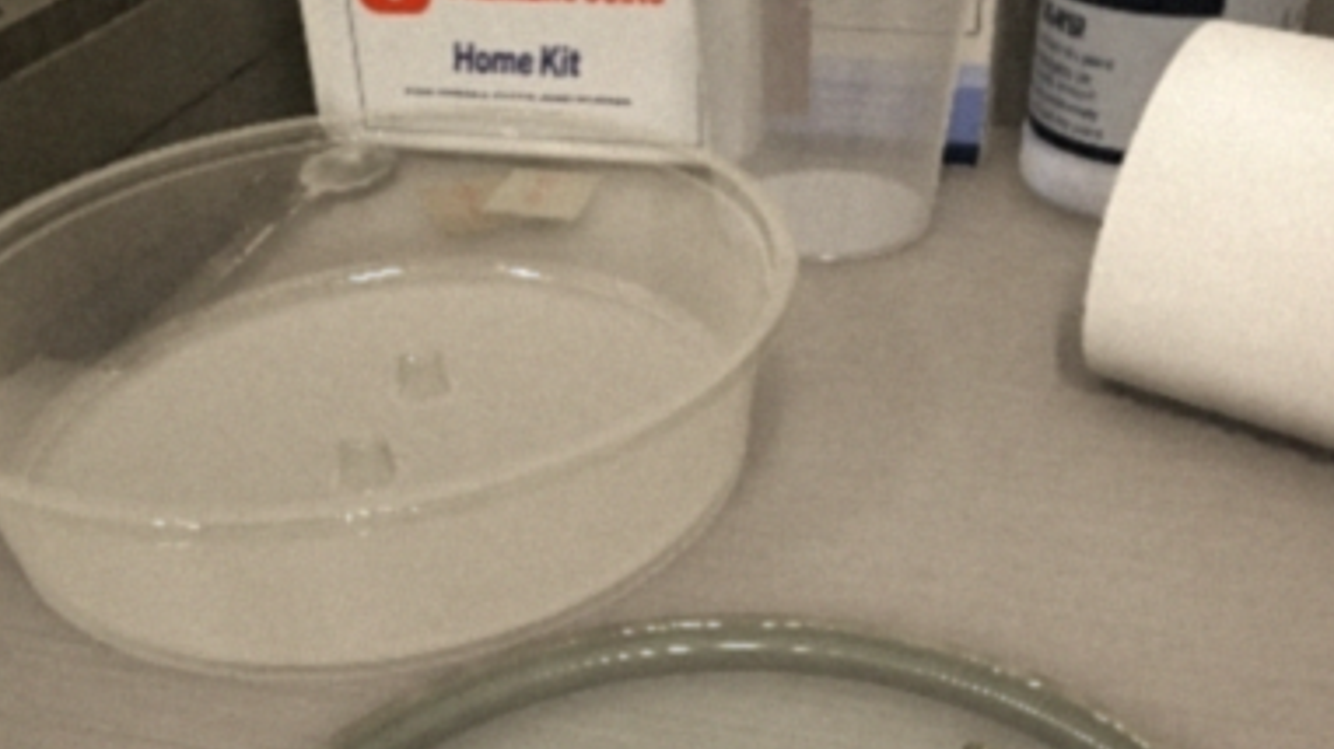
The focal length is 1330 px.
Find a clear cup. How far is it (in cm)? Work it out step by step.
Location: (852, 127)
Edges: (700, 78), (955, 78)
Size in pixels = 955 - 700 = 255 px
Actual size: about 9.5 cm
Distance = focal length * actual size / size in pixels = 1330 * 9.5 / 255 = 49.5 cm
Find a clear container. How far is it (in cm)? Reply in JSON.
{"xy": [264, 355], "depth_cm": 47.0}
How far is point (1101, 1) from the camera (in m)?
0.49
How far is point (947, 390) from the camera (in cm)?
44.3
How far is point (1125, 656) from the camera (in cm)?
33.9
